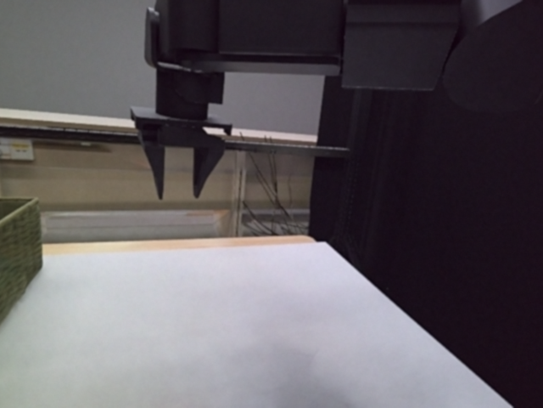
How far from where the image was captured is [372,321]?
0.474 meters

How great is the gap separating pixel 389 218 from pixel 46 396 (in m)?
1.374

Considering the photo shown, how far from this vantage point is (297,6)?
252 millimetres

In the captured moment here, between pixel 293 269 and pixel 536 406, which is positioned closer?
pixel 293 269

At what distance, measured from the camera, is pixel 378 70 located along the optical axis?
25.7 cm

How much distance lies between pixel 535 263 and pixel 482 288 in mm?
210

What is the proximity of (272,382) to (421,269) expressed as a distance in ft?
4.001

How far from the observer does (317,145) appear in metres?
1.534

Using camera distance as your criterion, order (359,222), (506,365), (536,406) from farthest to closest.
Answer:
(359,222)
(506,365)
(536,406)

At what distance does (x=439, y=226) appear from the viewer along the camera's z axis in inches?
50.47

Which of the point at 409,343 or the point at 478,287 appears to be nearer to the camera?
the point at 409,343

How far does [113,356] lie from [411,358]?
1.178 ft

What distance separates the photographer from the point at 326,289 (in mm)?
556

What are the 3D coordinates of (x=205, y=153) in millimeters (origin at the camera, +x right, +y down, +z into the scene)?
(-76, -59, 382)

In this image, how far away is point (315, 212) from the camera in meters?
1.634

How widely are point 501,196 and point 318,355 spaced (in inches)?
38.71

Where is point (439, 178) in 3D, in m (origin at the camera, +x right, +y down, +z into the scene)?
(0.689, -0.106, 1.288)

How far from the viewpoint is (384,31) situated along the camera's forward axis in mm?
227

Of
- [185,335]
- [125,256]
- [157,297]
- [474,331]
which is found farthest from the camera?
[474,331]

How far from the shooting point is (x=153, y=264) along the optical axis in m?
0.597

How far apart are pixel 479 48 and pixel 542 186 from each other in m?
0.954

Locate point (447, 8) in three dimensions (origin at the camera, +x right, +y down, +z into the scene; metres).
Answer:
(0.120, -0.133, 0.213)

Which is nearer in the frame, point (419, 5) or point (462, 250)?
point (419, 5)
